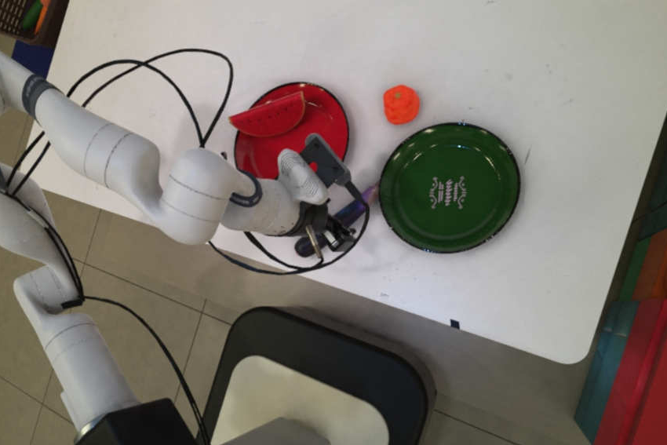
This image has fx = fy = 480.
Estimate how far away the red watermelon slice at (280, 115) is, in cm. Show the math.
Actual size: about 13.9 cm
Edge pixels: (239, 130), (305, 107)
Size in the image = sqrt((305 - 239)^2 + (130 - 107)^2) = 70 px
Depth = focal length * actual size / size in the image = 480 * 13.9 / 70 = 95.3 cm
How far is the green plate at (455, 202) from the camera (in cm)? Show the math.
Actual size: about 22.5 cm
Edge pixels: (378, 188), (520, 188)
Size in the image = 520 - 378 = 142 px
Depth = focal length * actual size / size in the image = 480 * 22.5 / 142 = 76.1 cm
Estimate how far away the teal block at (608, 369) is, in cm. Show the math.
Actual size: about 30.0 cm
Edge pixels: (586, 438), (631, 300)
Size in the image = sqrt((631 - 586)^2 + (438 - 300)^2) = 145 px
Depth = focal length * actual size / size in the image = 480 * 30.0 / 145 = 99.3 cm
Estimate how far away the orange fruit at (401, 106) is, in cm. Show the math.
Actual size: about 6.9 cm
Edge pixels: (401, 84), (401, 124)
Size in the image = 124 - 84 = 40 px
Depth = focal length * actual size / size in the image = 480 * 6.9 / 40 = 82.8 cm
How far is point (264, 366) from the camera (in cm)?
126.1
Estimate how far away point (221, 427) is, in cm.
129.4
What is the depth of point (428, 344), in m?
1.33
